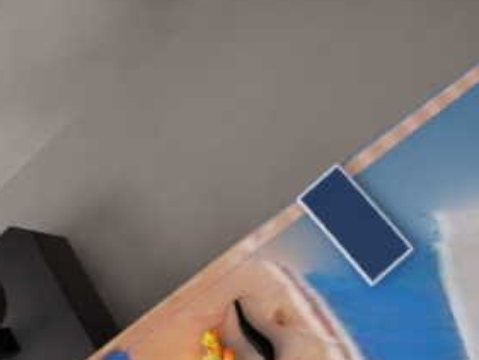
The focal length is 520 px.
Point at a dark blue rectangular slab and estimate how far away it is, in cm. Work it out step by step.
Pixel: (375, 251)
Opposite edges: (317, 180), (393, 267)
Span in the image = sqrt((393 - 317)**2 + (267 - 180)**2) = 116 px
True span ~ 15.8 cm
Depth = focal length * true span / span in the image = 520 * 15.8 / 116 = 70.8 cm
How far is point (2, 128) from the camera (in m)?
1.80
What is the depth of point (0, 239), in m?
1.48
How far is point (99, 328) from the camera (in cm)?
148.1
